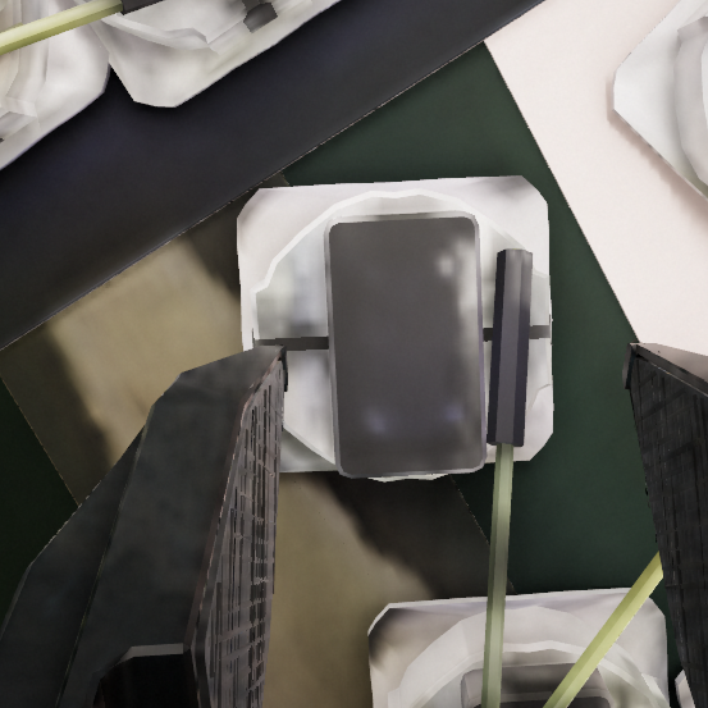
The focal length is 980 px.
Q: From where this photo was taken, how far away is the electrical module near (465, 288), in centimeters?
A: 13.9 cm or so.
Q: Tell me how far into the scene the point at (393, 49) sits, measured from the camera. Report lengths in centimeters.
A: Depth: 15.5 cm.
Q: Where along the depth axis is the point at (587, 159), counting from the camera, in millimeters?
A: About 161 mm from the camera.
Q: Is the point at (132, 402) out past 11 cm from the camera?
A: yes
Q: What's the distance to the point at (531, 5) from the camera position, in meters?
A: The depth is 0.154 m.
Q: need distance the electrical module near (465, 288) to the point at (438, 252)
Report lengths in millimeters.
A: 6 mm or so.
